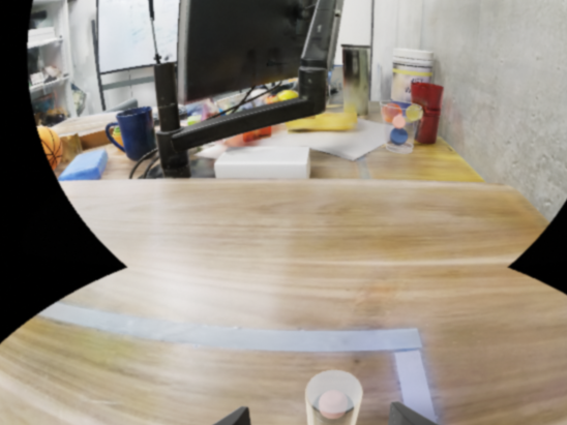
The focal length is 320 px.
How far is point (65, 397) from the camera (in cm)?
13.6
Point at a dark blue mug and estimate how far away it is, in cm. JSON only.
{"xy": [143, 132], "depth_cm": 57.6}
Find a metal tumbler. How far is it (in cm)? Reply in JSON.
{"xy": [355, 88], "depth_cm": 86.6}
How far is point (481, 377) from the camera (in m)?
0.17
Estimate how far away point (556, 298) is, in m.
0.22
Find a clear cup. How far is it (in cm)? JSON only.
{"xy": [399, 112], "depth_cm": 58.3}
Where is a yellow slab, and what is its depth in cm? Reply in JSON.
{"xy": [346, 123], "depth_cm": 78.0}
